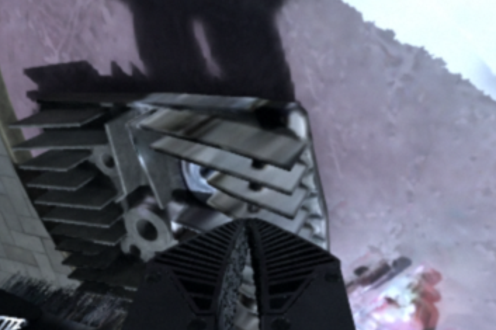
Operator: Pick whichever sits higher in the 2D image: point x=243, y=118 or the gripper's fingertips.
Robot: Point x=243, y=118.
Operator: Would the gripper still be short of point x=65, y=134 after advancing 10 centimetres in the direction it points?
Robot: No.
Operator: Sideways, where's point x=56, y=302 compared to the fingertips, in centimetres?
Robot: Left: 10.9 centimetres.
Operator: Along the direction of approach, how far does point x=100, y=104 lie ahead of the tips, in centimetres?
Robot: Roughly 5.1 centimetres.
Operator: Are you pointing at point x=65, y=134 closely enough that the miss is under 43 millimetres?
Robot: No.
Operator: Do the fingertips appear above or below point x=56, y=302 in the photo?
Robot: Above.
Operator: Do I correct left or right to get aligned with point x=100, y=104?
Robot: Left.
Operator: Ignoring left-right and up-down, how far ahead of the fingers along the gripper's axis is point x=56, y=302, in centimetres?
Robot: Roughly 3.1 centimetres.
